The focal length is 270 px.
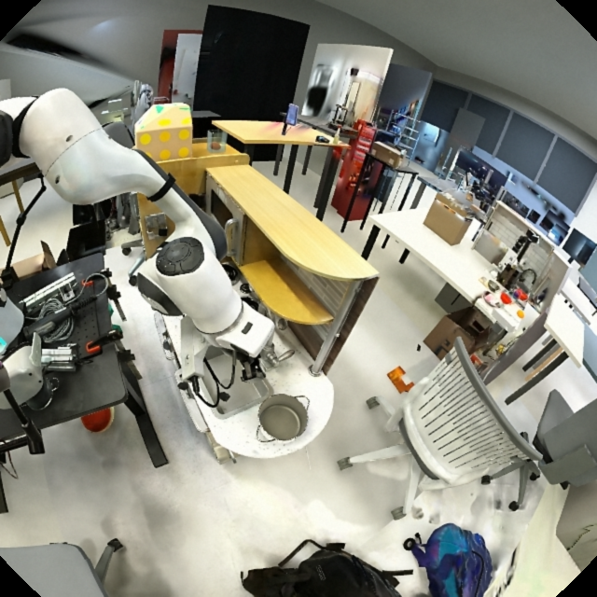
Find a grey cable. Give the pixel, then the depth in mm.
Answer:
[53, 304], 561 mm

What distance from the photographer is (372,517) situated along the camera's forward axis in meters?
0.94

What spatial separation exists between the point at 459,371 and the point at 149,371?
139.0 centimetres

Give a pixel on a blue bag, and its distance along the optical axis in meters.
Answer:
(463, 556), 0.643 meters

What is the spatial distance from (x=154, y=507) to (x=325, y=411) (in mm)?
893

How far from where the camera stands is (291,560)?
75.8 centimetres

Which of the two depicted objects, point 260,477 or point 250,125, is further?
point 250,125

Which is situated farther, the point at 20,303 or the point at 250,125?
the point at 250,125

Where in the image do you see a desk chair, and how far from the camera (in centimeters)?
(436,411), 78.2 centimeters

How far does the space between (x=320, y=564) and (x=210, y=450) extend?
2.265 ft

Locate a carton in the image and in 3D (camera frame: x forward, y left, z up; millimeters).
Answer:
(450, 211), at (1607, -1047, 602)

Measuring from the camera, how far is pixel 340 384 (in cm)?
144.5

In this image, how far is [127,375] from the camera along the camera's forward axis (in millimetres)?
1164

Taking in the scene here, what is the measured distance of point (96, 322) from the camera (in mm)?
600

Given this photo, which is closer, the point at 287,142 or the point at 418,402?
the point at 418,402

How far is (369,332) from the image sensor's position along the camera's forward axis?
1765 mm

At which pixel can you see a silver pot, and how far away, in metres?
(277, 426), 0.675 metres

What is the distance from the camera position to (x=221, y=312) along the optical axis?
37.7 centimetres

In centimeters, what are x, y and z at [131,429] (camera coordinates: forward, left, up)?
(101.5, 79.0, -62.2)

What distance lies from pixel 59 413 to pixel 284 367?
0.65m

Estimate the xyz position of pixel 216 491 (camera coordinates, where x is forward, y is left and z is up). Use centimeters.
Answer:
(92.9, 35.2, -83.0)

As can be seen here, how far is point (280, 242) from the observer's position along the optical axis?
21.05 inches
